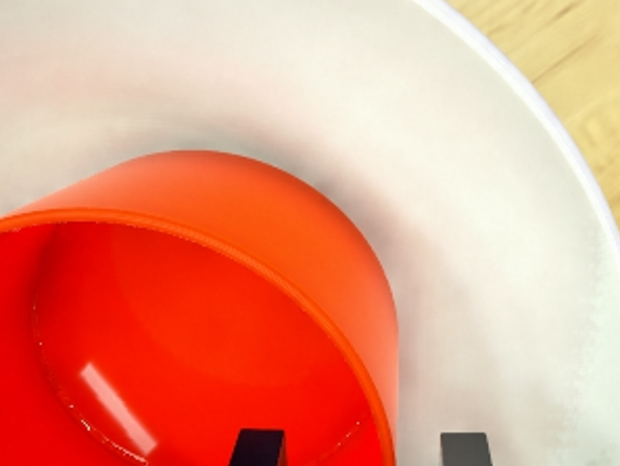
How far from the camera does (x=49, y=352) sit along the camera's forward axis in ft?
0.527

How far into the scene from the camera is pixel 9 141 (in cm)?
13.4

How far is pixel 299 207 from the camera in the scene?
0.400 feet

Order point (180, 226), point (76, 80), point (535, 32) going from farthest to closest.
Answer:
point (535, 32) > point (76, 80) > point (180, 226)

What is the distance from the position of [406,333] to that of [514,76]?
0.257 feet

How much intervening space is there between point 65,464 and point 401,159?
0.337 ft

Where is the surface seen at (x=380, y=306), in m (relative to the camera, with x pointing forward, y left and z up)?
(0.124, -0.014, -0.014)

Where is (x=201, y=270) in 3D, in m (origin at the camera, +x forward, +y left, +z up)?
(0.148, 0.023, -0.008)

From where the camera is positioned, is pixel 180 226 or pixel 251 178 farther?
pixel 251 178

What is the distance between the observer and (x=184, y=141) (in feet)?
0.459

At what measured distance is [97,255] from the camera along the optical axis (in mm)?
150

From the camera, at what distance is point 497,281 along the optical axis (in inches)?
4.72

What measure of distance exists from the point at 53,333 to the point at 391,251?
3.15 inches

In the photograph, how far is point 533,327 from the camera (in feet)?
0.385

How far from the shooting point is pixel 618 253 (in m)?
0.089

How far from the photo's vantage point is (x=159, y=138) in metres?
0.140

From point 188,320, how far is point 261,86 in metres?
0.061

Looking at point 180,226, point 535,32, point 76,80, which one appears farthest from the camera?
point 535,32

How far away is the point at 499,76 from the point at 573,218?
27 mm

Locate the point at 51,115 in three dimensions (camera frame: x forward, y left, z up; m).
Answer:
(0.131, 0.049, 0.022)

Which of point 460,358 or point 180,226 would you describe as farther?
point 460,358

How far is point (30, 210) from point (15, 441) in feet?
0.233
